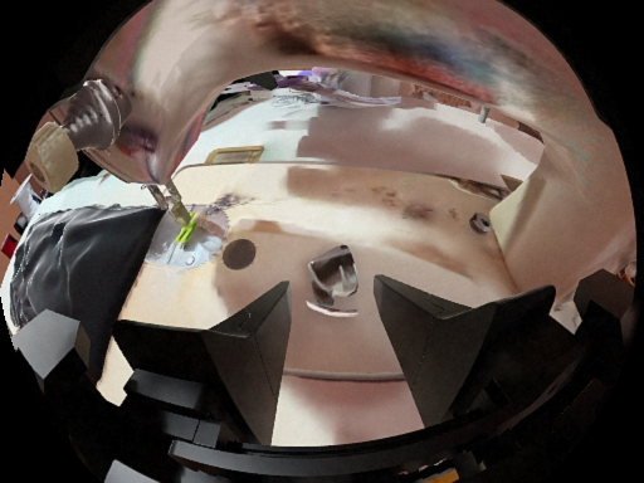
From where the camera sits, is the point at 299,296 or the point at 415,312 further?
the point at 299,296

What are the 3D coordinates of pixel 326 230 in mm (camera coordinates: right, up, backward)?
(3, 8, -163)

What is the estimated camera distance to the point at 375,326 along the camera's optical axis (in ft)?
0.407

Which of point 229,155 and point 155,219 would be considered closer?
point 155,219

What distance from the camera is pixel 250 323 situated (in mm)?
60

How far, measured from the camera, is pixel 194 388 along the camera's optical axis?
35 mm

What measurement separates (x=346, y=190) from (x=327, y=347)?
0.126m

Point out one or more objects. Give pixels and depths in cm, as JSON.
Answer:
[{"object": "small metal sewing attachment", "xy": [328, 282], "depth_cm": 13.2}]

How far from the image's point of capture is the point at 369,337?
0.120 meters

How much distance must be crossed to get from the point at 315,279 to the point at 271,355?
7.1cm

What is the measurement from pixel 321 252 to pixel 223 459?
0.137m

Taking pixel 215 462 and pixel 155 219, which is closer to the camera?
pixel 215 462

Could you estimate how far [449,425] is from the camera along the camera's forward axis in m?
0.032

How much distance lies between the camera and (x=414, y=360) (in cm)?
6.6

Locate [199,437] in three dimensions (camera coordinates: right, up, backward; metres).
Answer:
(-0.024, -0.039, -0.028)

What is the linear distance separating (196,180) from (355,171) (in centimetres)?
16.0

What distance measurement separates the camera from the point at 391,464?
19 mm

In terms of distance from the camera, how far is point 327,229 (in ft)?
0.538
